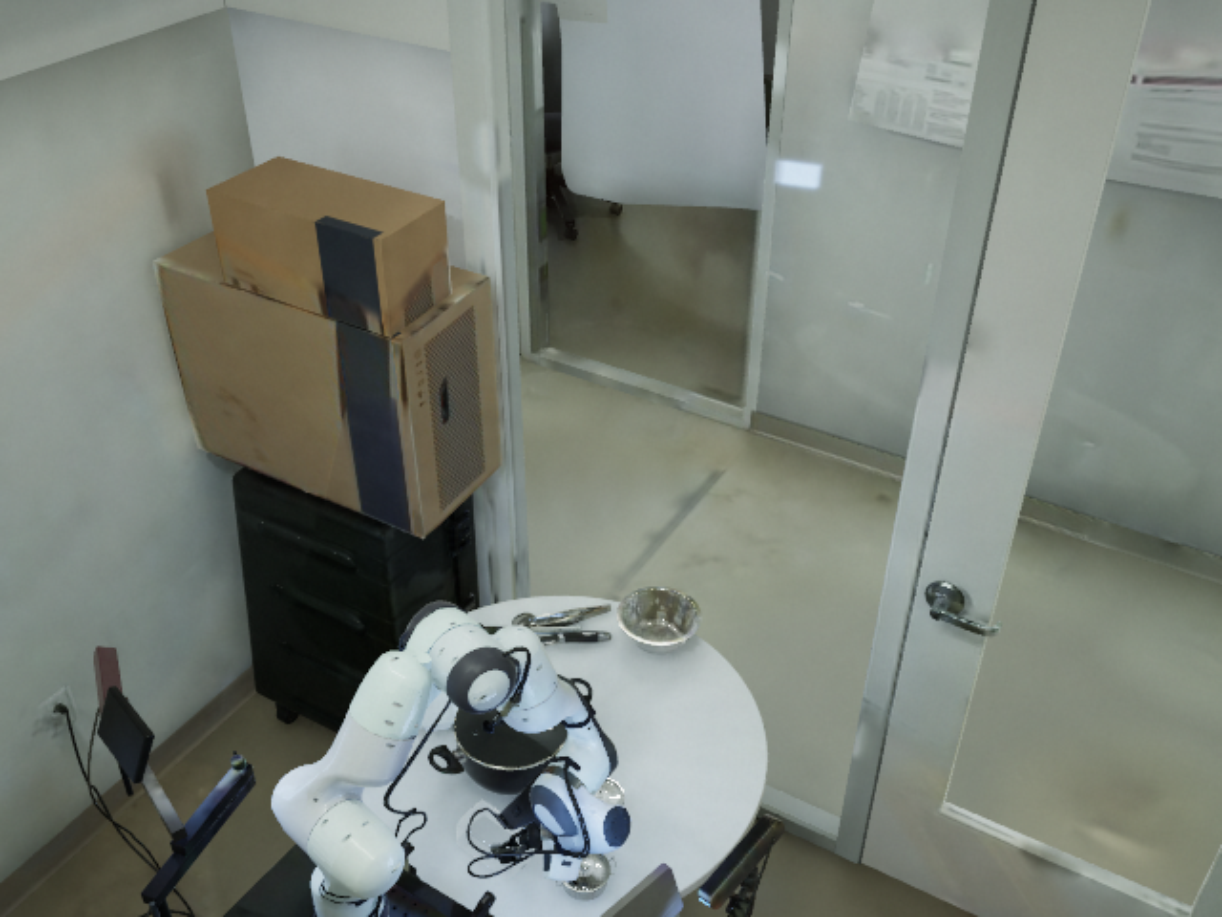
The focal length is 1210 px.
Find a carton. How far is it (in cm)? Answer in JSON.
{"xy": [390, 430], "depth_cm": 270.9}
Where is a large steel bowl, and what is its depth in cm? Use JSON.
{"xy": [659, 623], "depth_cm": 292.0}
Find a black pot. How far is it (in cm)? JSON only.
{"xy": [482, 774], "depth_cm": 245.4}
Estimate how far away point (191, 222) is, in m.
2.943
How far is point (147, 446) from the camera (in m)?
3.038
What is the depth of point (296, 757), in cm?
350.9
